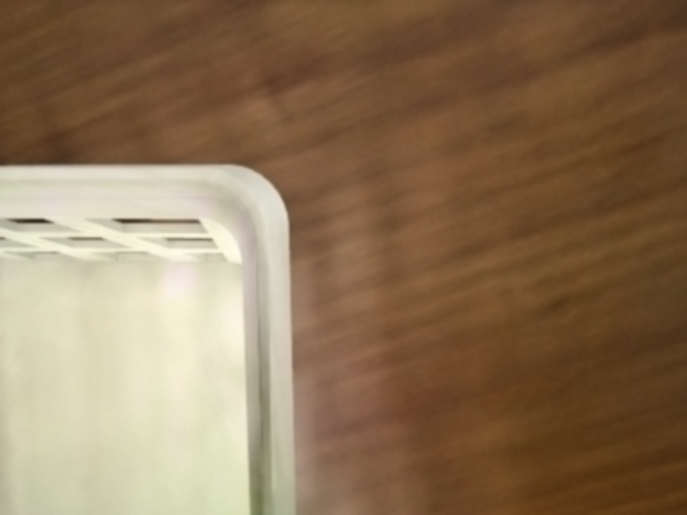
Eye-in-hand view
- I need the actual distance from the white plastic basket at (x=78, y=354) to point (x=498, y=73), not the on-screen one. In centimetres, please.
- Best guess: 9.2 centimetres.
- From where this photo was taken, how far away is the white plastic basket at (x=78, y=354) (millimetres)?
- It's 203 millimetres away.
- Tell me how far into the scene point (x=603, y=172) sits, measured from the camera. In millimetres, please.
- Depth: 180 millimetres.
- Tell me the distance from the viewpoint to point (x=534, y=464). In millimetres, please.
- The depth is 189 millimetres.
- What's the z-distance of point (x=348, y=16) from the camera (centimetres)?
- The depth is 18.6 centimetres.
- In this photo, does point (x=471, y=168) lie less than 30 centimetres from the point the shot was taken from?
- Yep.
